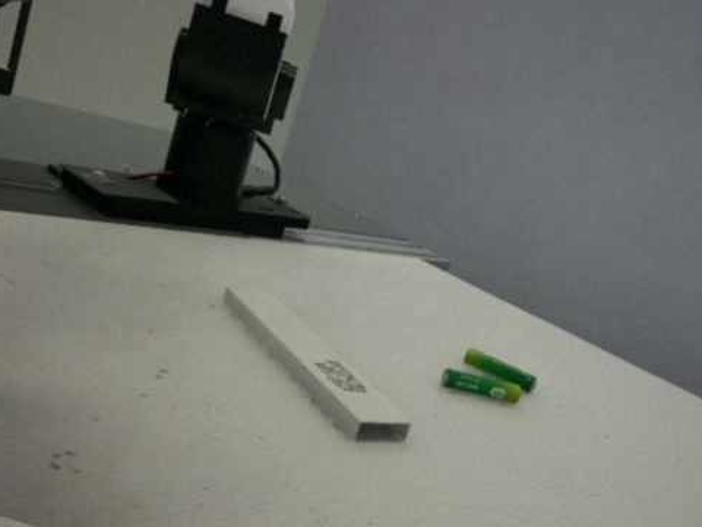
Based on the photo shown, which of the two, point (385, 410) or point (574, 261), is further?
point (574, 261)

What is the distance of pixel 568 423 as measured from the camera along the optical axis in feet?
1.309

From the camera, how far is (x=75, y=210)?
518 mm

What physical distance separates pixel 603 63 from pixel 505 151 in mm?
127

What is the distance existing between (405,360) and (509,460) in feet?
0.338

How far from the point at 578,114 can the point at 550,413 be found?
1.272 feet

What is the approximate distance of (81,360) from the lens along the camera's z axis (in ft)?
0.965

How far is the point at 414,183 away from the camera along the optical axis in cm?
84.2

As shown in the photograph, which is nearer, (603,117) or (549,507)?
(549,507)

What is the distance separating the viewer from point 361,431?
0.310m

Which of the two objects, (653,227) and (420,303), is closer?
(420,303)

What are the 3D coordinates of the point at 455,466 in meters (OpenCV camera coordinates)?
(0.043, 0.083, 0.305)

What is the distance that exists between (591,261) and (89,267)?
0.458 meters

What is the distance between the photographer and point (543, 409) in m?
0.410

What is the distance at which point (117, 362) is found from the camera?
0.993ft

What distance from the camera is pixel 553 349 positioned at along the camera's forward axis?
552 mm

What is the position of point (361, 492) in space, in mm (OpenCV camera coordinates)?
(4, 80, 261)
